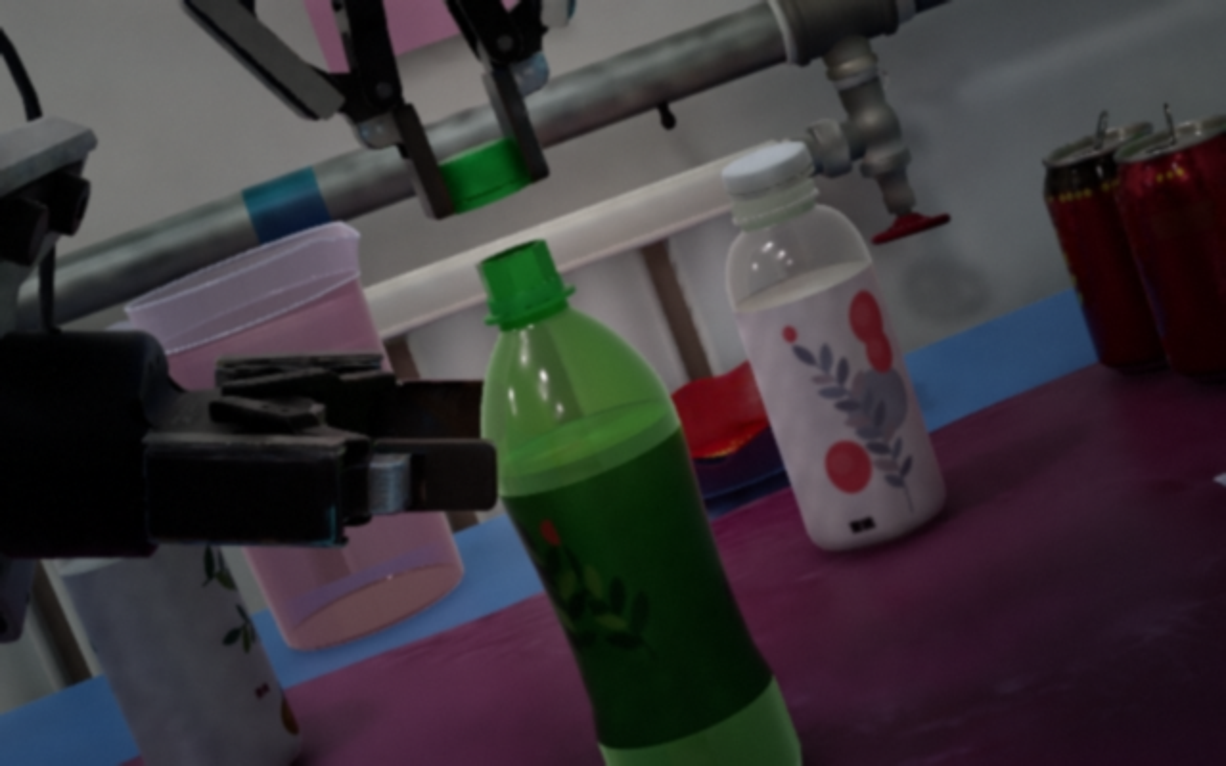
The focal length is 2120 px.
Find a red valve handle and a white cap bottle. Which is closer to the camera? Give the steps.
Red valve handle: at (905, 223), depth ~ 129.4 cm
White cap bottle: at (868, 439), depth ~ 91.8 cm
Depths: 91.8 < 129.4
Closer to the camera: white cap bottle
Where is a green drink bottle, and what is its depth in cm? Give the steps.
Position in the image: (552, 370)
Endpoints: (526, 553), (698, 490)
Span in the image = sqrt((698 - 526)**2 + (553 - 490)**2) = 183 px
Real span ~ 6.0 cm
Distance from the camera = focal length * real span / span in the image = 2120 * 6.0 / 183 = 69.5 cm
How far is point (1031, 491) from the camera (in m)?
0.929
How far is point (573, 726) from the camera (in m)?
0.854
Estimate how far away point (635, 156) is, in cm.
133.4
